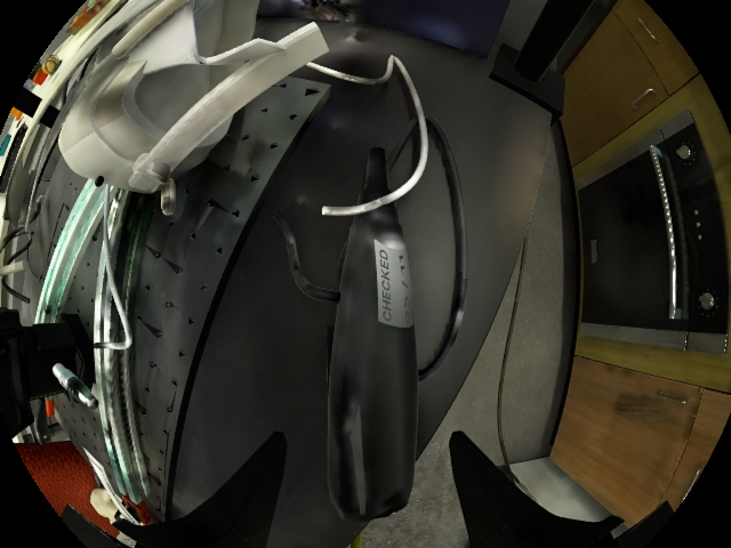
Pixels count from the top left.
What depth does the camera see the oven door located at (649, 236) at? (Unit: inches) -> It's roughly 17.5 in from the lens.
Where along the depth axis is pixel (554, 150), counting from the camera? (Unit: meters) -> Roughly 0.969 m.
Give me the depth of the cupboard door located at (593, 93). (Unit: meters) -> I'd say 0.597 m.
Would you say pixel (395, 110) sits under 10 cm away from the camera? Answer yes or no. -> No.
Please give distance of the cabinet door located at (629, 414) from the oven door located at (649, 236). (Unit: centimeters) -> Close to 51.5 cm.
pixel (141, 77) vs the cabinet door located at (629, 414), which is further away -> The farther one is the cabinet door located at (629, 414).
